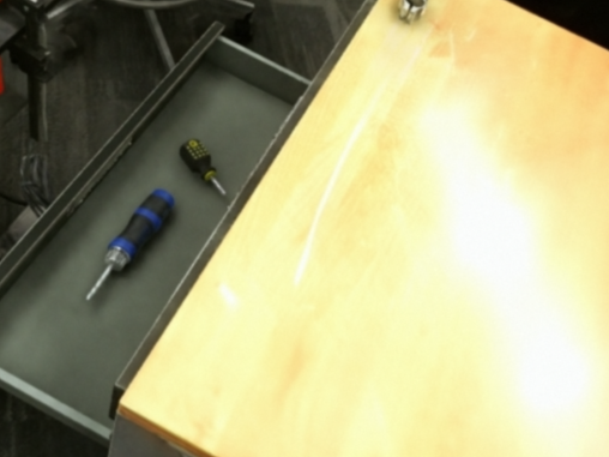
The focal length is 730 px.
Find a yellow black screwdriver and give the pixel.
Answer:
(199,163)

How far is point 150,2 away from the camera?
1.71 metres

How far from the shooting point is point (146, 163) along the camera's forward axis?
1.00 meters

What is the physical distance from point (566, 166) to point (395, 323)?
1.008ft

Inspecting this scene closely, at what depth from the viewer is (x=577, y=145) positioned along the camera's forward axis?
2.695ft

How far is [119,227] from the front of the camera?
927 millimetres

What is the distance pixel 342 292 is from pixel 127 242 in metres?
0.36

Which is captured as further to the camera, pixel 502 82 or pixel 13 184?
pixel 13 184

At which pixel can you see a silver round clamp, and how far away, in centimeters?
(415, 0), 88.6 centimeters

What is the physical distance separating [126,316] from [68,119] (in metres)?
1.05

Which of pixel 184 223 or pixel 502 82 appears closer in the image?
pixel 502 82

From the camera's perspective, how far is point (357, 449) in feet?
1.79

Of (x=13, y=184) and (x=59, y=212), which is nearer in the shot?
(x=59, y=212)

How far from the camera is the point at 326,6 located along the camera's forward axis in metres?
2.33

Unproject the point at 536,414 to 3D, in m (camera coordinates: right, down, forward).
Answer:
(0.188, 0.151, 0.606)

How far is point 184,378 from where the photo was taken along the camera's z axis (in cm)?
53.7

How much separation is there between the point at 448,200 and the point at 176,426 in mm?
350

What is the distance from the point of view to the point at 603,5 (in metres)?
2.00

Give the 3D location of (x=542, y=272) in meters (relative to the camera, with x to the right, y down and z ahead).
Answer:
(0.222, 0.042, 0.698)
